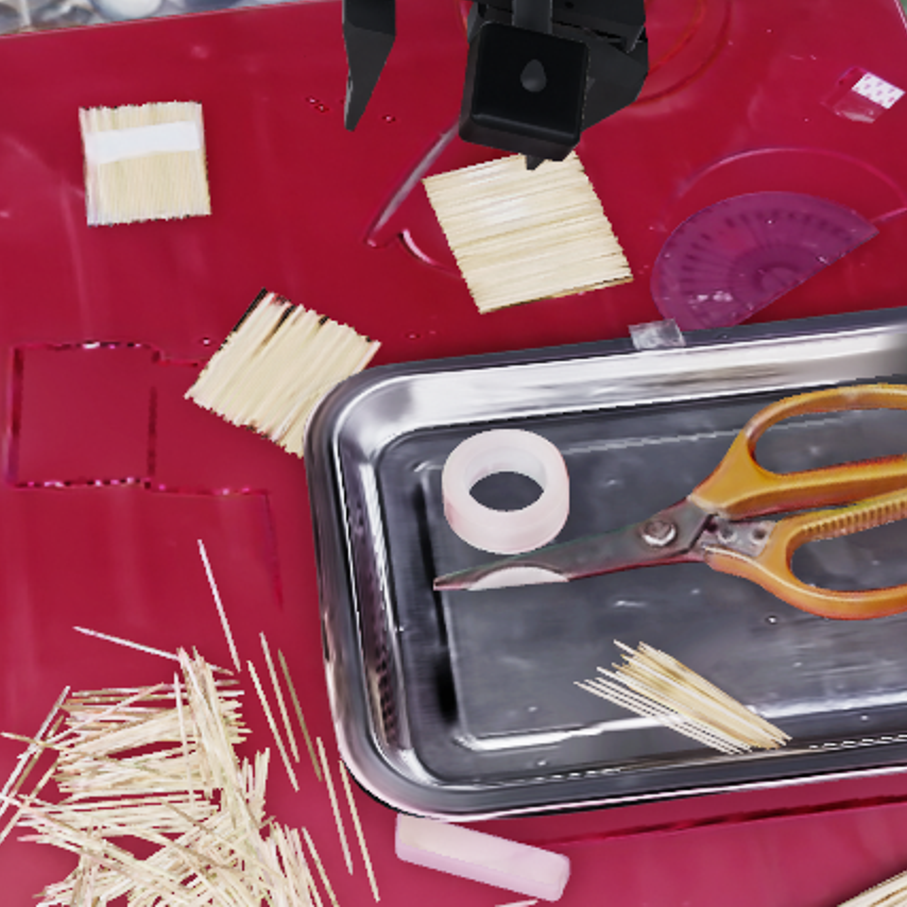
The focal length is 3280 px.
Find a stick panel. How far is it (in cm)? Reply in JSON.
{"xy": [149, 147], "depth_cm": 139.5}
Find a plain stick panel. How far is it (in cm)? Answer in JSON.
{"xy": [279, 391], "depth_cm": 130.2}
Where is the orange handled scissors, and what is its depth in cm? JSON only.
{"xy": [886, 487], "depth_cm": 124.2}
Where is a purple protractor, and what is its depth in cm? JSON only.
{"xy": [697, 275], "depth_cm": 134.2}
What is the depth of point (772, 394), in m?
1.298
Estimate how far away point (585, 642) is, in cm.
121.5
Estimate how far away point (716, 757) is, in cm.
117.8
